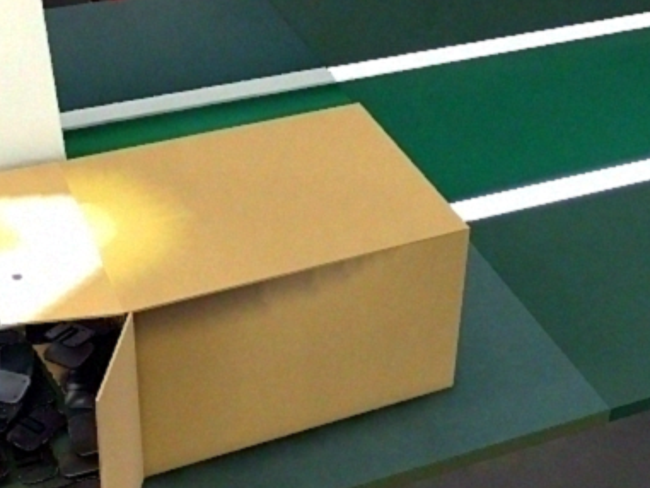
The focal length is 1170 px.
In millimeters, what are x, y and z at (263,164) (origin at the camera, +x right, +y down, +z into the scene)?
(-71, -92, 1353)

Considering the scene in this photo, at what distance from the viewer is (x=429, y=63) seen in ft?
6.73

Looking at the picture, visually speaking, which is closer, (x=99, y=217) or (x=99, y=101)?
(x=99, y=217)

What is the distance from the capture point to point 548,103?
6.413 feet

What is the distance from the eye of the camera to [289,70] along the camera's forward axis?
79.64 inches

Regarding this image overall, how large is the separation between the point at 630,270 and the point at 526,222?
6.55 inches

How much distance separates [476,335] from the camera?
1473 millimetres

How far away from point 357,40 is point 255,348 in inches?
40.08

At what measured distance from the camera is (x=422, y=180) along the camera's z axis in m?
1.33

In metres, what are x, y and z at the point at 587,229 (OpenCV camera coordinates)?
(0.373, -0.021, 1.660)

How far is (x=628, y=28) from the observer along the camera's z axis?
85.86 inches

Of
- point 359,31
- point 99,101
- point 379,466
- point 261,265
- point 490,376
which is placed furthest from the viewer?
point 359,31

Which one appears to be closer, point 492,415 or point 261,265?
point 261,265

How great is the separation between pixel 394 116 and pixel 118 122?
0.45 m

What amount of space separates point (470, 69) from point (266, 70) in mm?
356

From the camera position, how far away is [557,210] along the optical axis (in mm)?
1696

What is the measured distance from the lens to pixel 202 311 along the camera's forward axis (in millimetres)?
1176

